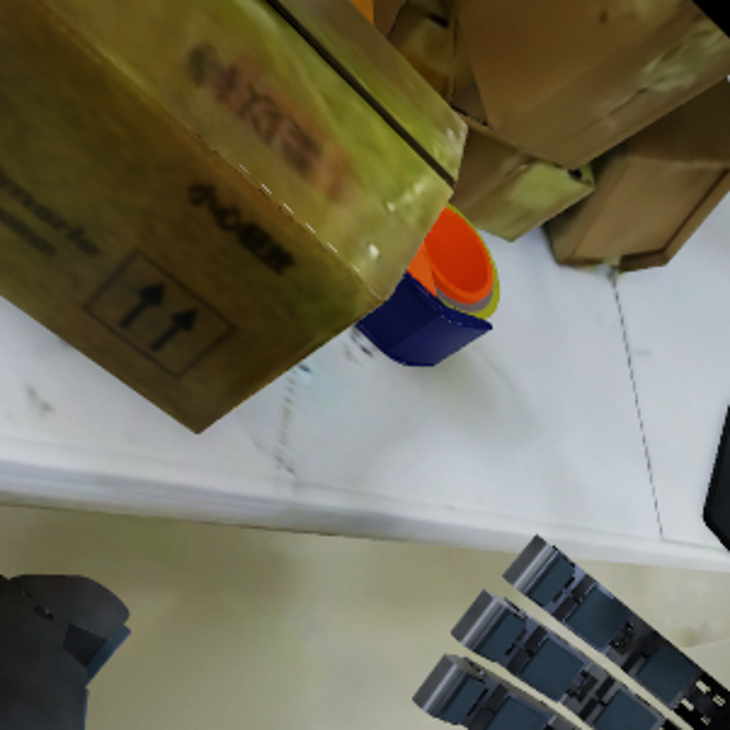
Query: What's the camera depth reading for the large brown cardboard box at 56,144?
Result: 37.3 centimeters
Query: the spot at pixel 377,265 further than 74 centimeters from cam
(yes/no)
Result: no
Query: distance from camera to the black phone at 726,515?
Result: 77.0 centimeters
